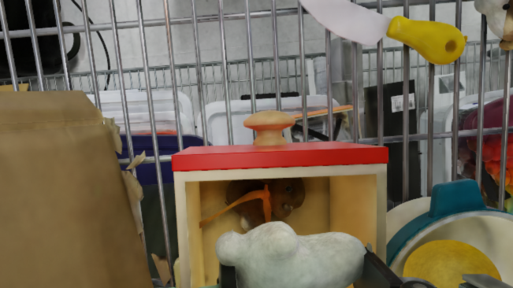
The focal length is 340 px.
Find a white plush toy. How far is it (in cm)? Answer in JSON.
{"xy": [313, 266], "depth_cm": 14.2}
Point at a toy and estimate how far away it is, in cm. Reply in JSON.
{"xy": [444, 40], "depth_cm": 24.5}
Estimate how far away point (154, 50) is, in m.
0.958
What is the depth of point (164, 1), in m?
0.252
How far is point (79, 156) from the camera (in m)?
0.223
